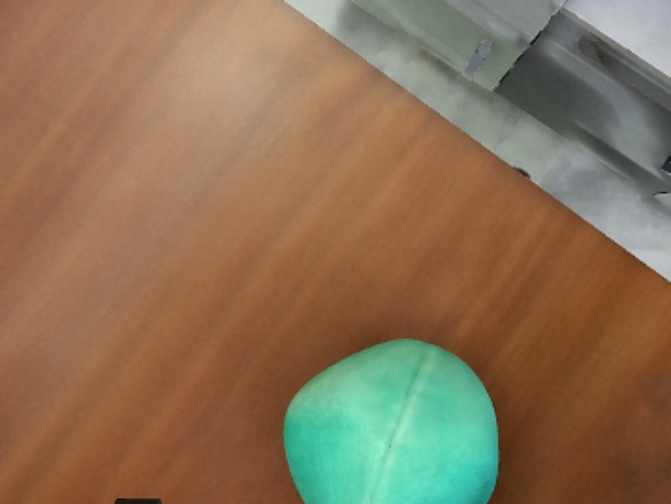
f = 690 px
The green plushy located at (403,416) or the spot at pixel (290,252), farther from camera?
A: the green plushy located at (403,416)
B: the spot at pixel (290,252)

B

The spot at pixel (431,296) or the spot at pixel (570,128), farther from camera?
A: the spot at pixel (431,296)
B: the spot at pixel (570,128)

B

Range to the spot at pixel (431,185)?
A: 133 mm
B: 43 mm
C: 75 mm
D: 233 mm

D

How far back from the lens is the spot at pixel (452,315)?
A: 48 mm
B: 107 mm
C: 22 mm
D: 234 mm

D

